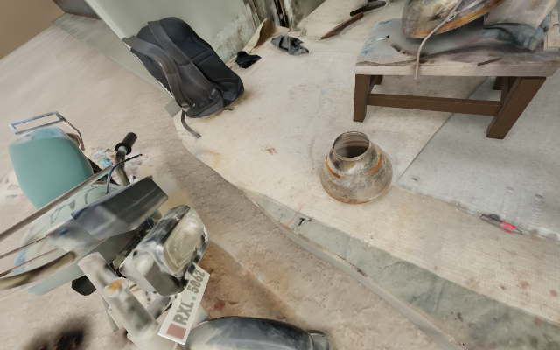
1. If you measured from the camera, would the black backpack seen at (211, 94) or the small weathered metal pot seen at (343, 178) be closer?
The small weathered metal pot is nearer the lens.
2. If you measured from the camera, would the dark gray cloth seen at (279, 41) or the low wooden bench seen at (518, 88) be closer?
The low wooden bench is nearer the lens.
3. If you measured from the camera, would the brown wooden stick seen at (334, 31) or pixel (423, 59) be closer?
Pixel (423, 59) is nearer the lens.
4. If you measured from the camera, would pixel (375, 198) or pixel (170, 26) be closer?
Pixel (375, 198) is nearer the lens.
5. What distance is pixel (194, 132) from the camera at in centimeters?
Around 119.7 centimetres.
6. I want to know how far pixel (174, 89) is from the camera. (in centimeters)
Estimated at 104.6 centimetres.
